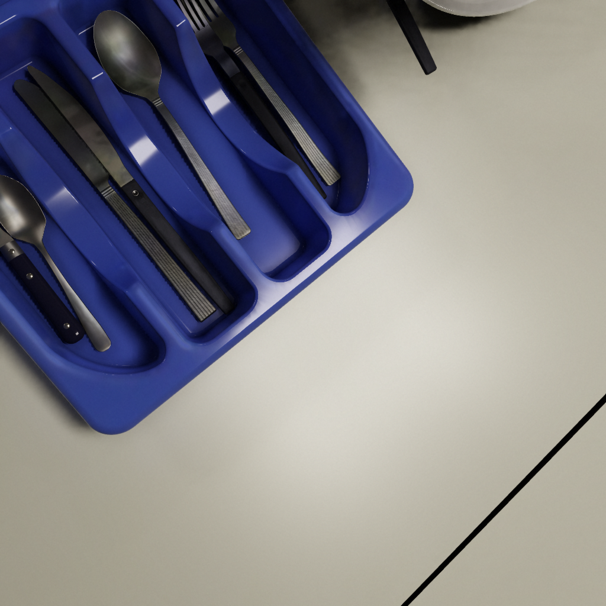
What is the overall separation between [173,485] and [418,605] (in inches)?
8.52

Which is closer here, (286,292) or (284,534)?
(286,292)

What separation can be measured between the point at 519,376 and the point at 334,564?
21.7 centimetres

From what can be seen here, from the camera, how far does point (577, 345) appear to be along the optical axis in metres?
0.508

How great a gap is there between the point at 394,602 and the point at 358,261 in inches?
10.49

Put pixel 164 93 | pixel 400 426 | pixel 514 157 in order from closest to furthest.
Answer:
pixel 164 93 → pixel 400 426 → pixel 514 157

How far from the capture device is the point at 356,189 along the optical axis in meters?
0.430

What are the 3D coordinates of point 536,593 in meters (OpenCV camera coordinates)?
(0.195, 0.242, 0.480)

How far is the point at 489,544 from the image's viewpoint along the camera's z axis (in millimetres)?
472

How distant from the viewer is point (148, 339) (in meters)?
0.411

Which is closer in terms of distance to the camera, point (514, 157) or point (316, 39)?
point (316, 39)

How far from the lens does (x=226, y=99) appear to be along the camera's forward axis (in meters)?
0.434

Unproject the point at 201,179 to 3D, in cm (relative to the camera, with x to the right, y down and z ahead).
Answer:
(-7.5, -9.1, 42.4)

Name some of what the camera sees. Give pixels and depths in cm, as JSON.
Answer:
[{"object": "ribbed knife", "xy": [133, 223], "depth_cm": 40.9}, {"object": "ribbed fork", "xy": [331, 173], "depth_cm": 45.3}, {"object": "steel teaspoon", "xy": [28, 218], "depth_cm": 39.4}]

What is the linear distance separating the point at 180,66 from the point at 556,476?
17.64 inches

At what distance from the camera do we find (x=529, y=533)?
48.2cm

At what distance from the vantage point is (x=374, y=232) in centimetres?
46.5

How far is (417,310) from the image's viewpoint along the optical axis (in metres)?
0.470
